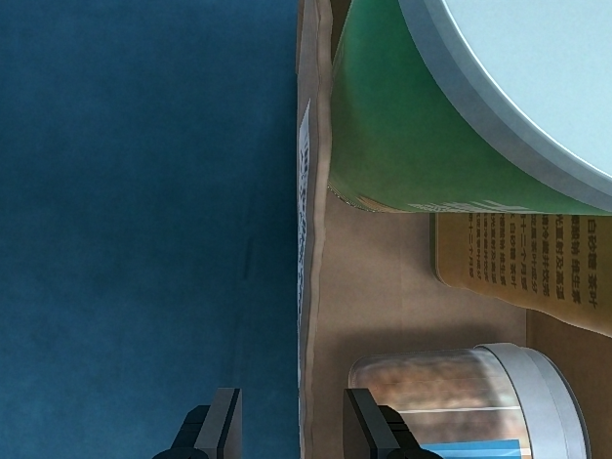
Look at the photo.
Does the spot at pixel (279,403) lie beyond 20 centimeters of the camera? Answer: yes
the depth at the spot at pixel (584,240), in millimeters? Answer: 123 millimeters
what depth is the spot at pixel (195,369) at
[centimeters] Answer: 25.7 centimeters
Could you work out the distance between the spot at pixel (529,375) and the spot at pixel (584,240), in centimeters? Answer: 10.1 centimeters
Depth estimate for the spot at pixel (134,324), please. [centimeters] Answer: 25.4 centimeters
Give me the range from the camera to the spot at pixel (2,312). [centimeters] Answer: 25.0 centimeters
